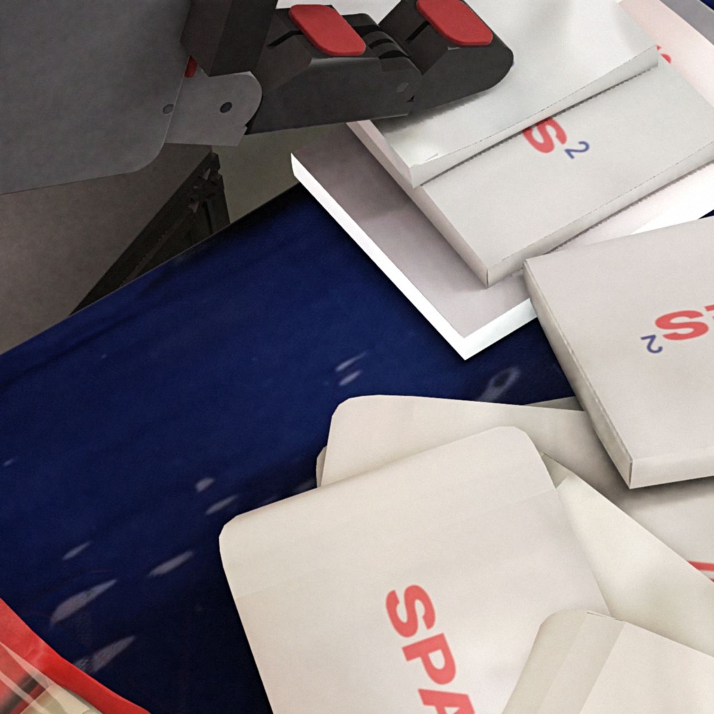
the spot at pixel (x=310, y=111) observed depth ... 911 millimetres
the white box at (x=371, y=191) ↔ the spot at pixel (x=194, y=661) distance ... 241 millimetres
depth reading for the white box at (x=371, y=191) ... 987 millimetres
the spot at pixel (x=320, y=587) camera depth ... 837 millimetres
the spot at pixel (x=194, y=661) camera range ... 884 millimetres
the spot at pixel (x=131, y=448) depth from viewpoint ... 944 millimetres
